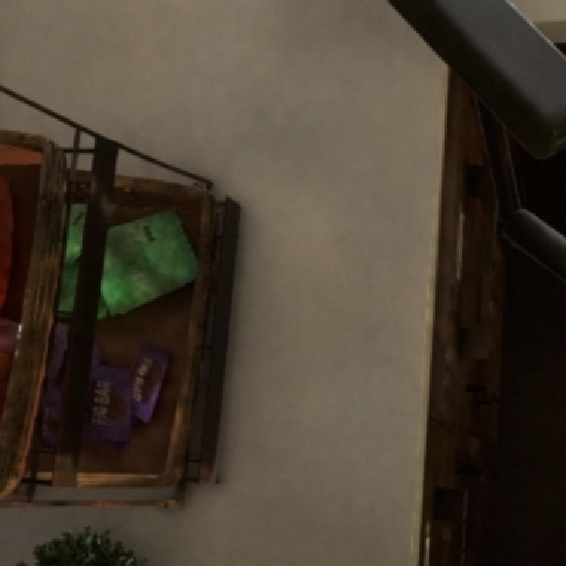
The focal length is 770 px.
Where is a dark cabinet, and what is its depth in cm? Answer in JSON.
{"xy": [455, 270], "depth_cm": 80.0}
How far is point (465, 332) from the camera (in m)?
0.836
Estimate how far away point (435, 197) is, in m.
0.754
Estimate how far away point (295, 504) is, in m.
0.734
